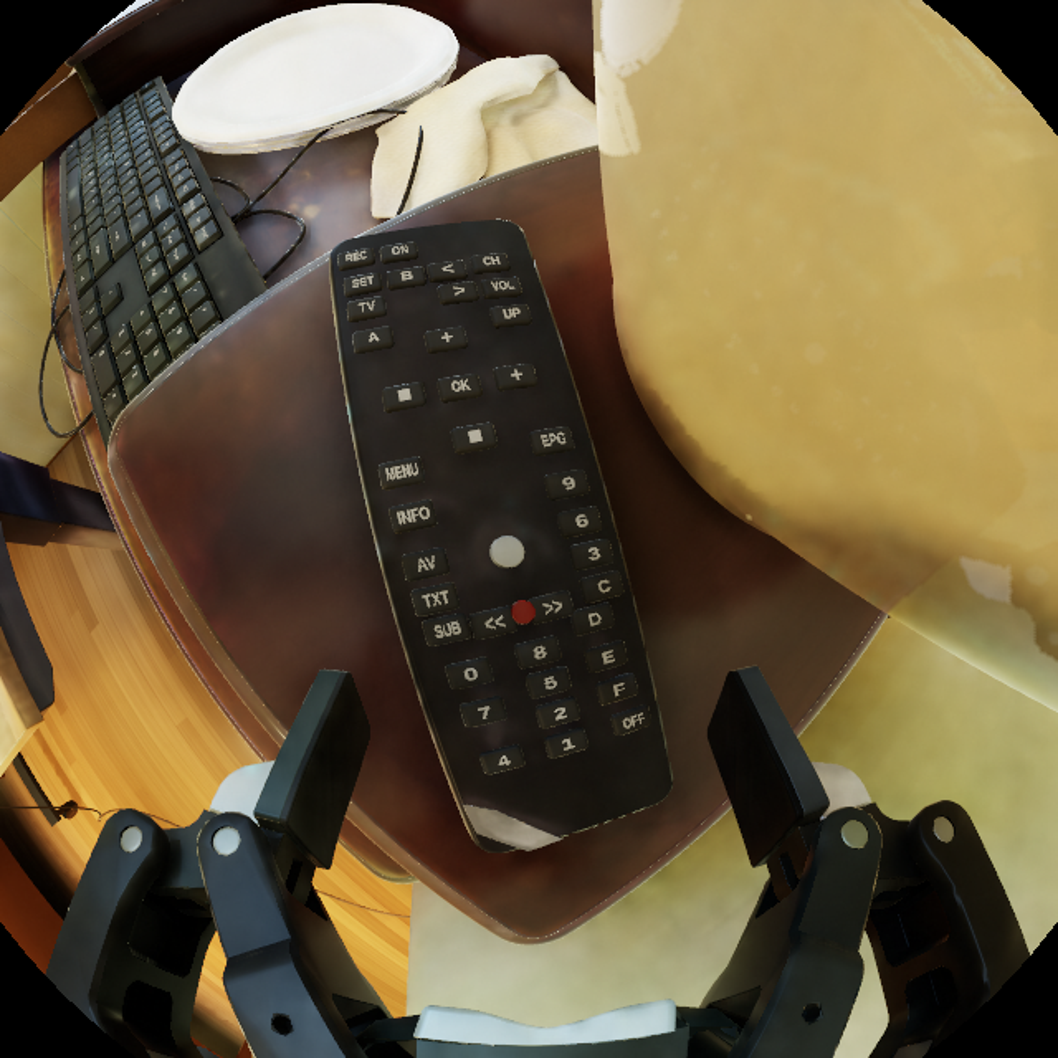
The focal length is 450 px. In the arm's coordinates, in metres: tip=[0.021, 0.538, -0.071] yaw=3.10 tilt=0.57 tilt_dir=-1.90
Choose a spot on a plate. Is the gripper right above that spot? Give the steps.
Plate: pixel (283, 98)
Spot straight below the gripper: (526, 658)
Offset right in the picture ≈ -0.185 m
Offset up in the picture ≈ 0.392 m
Picture right, in the arm's axes = (cos(yaw), sin(yaw)) = (cos(3.10), sin(3.10)) = (-0.999, 0.042)
Picture up, in the arm's axes = (-sin(yaw), cos(yaw)) = (-0.042, -0.999)
Move = offset right * picture right + offset up * picture up = -0.185 * (-0.999, 0.042) + 0.392 * (-0.042, -0.999) = (0.168, -0.399) m
Goal = tip + move = (0.021, 0.538) + (0.168, -0.399) = (0.189, 0.139) m
Length of the move = sqrt(0.168^2 + (-0.399)^2) = 0.433 m
Lined up (within 0.02 m)? 0.433 >= 0.02, so no
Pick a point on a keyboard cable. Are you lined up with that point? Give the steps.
Keyboard cable: pixel (243, 215)
Spot straight below the gripper: (526, 658)
Offset right in the picture ≈ -0.180 m
Offset up in the picture ≈ 0.260 m
Picture right, in the arm's axes = (cos(yaw), sin(yaw)) = (cos(3.10), sin(3.10)) = (-0.999, 0.042)
Picture up, in the arm's axes = (-sin(yaw), cos(yaw)) = (-0.042, -0.999)
Move = offset right * picture right + offset up * picture up = -0.180 * (-0.999, 0.042) + 0.260 * (-0.042, -0.999) = (0.169, -0.267) m
Goal = tip + move = (0.021, 0.538) + (0.169, -0.267) = (0.190, 0.271) m
Length of the move = sqrt(0.169^2 + (-0.267)^2) = 0.316 m
Lined up (within 0.02 m)? 0.316 >= 0.02, so no
